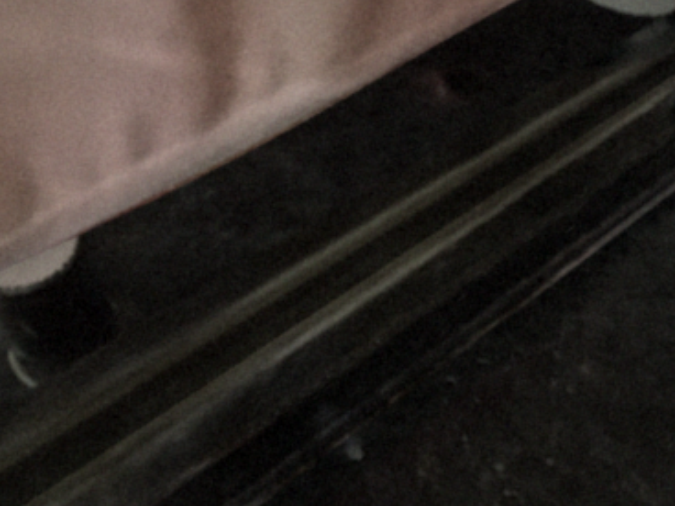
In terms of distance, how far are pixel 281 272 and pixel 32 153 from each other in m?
0.080

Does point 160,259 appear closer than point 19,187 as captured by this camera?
No

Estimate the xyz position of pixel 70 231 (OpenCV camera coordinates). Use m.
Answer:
(-0.028, -0.002, 0.062)

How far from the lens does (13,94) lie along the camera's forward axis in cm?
4.9

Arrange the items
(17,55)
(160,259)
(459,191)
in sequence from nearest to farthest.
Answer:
(17,55)
(160,259)
(459,191)

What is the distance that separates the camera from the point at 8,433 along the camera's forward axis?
0.100 metres

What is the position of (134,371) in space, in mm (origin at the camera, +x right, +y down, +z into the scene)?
(-40, 23, 116)

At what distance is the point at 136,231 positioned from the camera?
0.089 metres

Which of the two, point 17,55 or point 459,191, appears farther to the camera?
point 459,191

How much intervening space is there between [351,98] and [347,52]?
0.105 feet

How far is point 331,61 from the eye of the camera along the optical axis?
0.073 metres

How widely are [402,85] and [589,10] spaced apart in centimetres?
5.8

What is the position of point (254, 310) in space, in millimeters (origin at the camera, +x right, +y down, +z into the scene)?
(-19, 13, 134)

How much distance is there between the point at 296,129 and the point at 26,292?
4.9cm

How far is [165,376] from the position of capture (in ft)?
0.414

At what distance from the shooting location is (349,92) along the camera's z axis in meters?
0.078

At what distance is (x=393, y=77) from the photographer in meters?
0.110

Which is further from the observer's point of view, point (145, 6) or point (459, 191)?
point (459, 191)

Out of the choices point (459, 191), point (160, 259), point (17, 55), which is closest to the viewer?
point (17, 55)

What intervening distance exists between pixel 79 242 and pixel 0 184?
3.0 centimetres

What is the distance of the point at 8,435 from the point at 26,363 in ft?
0.064

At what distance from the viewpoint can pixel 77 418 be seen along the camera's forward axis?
0.113 m

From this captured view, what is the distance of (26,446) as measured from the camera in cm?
10.7
